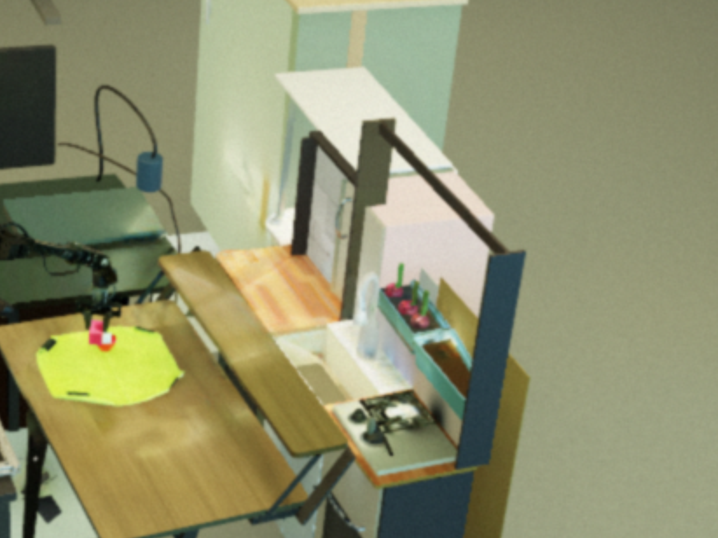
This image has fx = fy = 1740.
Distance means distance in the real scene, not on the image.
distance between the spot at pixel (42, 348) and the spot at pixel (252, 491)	2 feet.
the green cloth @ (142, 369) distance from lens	13 feet.
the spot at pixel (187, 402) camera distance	12 feet.
